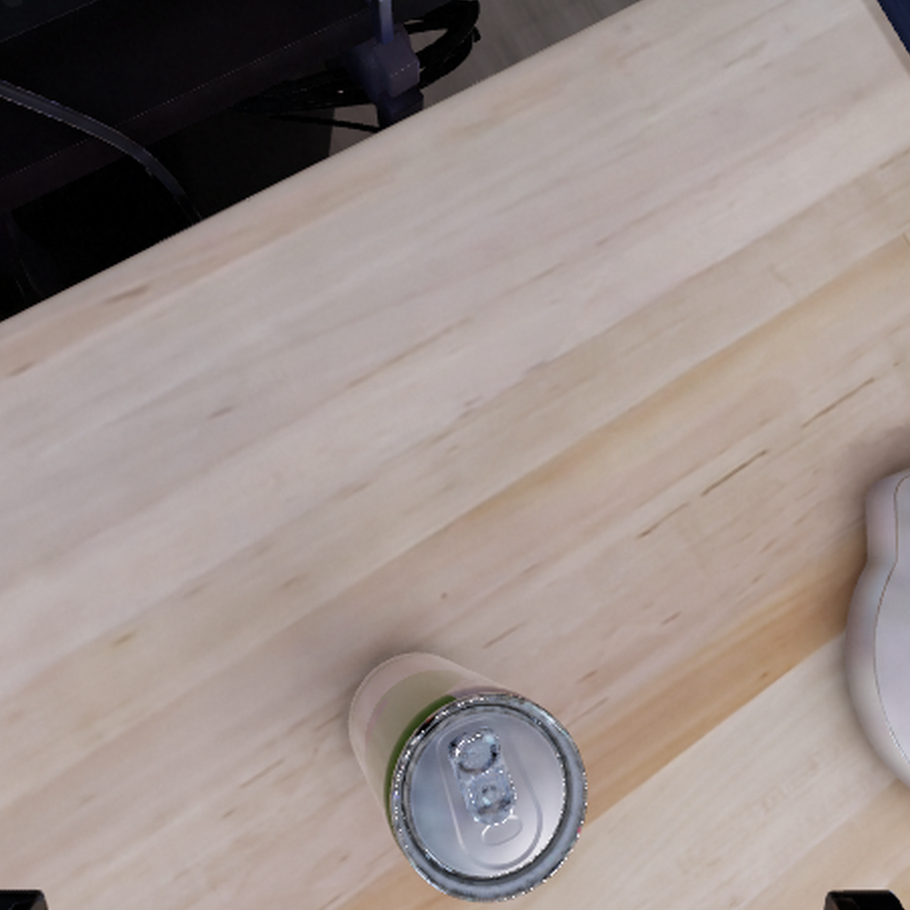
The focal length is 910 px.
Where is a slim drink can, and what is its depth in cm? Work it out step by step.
Pixel: (501, 781)
Endpoints: (381, 811), (564, 728)
Size in pixels = sqrt((564 - 381)**2 + (811 - 728)**2) = 201 px
Real size ~ 5.2 cm
Depth = focal length * real size / size in pixels = 910 * 5.2 / 201 = 23.5 cm
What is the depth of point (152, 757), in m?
0.34
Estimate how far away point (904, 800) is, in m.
0.40
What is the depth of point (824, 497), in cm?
41.4
